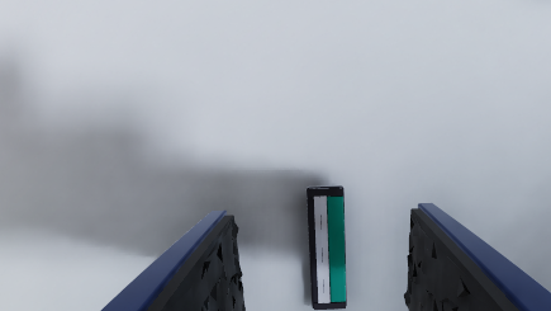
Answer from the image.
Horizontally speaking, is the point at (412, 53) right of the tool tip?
Yes
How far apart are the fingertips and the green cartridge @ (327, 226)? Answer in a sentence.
The straight-line distance between the gripper tips and the green cartridge @ (327, 226) is 2.3 centimeters.
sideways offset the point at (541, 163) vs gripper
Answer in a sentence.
For the fingers to line up with the point at (541, 163), the hand should shift 7.4 centimeters right.
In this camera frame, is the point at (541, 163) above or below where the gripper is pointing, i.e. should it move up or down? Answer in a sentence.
For pointing at the point at (541, 163), the required shift in the wrist image is up.
